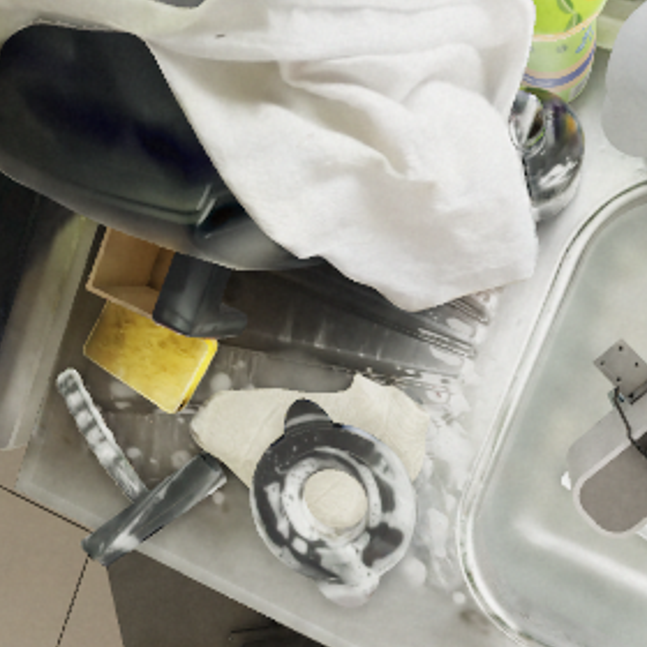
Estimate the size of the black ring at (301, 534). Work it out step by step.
True size: about 13.4 cm
Edges: (256, 464), (408, 549)
Size in pixels = sqrt((408 - 256)^2 + (549 - 464)^2) = 174 px
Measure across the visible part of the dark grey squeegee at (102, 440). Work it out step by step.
True size: about 16.0 cm
Edges: (57, 376), (164, 526)
Size in pixels = sqrt((164 - 57)^2 + (526 - 376)^2) = 184 px
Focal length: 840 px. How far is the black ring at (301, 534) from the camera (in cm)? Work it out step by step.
Depth = focal length * true size / size in pixels = 840 * 13.4 / 174 = 64.7 cm
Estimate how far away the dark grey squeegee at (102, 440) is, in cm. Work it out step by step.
Depth = focal length * true size / size in pixels = 840 * 16.0 / 184 = 73.0 cm
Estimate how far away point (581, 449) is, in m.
0.587
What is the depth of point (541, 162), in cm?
46.8
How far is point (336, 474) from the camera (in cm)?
66.8
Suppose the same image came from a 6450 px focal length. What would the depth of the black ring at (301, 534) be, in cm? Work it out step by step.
Depth = focal length * true size / size in pixels = 6450 * 13.4 / 174 = 496.7 cm
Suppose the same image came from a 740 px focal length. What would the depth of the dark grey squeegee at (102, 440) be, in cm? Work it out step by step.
Depth = focal length * true size / size in pixels = 740 * 16.0 / 184 = 64.3 cm
